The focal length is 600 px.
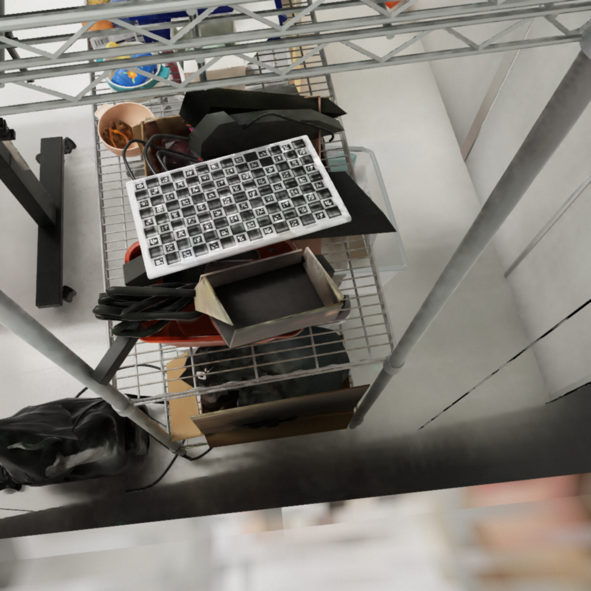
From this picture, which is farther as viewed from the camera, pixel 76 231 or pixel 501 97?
pixel 76 231

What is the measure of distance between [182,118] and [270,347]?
61.3 centimetres

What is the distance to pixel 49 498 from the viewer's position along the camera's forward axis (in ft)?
5.615

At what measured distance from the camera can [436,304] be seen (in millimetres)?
805

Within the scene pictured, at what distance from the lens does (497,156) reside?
188.8cm

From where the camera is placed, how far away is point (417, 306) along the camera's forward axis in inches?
76.61

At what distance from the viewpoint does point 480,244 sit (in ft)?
2.087

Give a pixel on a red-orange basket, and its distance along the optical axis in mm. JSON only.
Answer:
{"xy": [192, 318], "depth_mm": 838}

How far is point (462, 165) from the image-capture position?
2.144m

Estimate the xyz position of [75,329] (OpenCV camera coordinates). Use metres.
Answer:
(-0.693, 0.108, 1.895)

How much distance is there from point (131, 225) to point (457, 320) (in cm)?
112.9

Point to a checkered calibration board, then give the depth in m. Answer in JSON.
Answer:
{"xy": [183, 217], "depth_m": 0.873}

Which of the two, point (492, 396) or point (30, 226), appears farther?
point (30, 226)

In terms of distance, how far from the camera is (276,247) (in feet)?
3.273

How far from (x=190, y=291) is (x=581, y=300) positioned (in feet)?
3.796

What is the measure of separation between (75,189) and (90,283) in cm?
36.5

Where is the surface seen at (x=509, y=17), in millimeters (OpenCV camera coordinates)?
(127, -165, 357)

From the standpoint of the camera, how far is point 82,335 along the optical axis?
188.9 centimetres

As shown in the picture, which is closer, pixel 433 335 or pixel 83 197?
pixel 433 335
